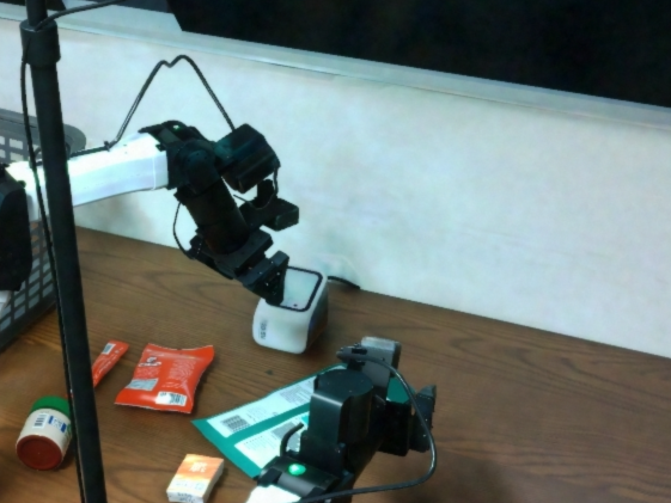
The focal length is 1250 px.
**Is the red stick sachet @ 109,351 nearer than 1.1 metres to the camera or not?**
no

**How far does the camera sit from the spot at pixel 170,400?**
1.8 metres

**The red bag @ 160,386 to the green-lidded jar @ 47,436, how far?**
0.2 metres

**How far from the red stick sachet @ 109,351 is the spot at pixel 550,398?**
0.7 metres

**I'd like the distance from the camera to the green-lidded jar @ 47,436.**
1.6 metres

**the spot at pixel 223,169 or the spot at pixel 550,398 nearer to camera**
the spot at pixel 223,169

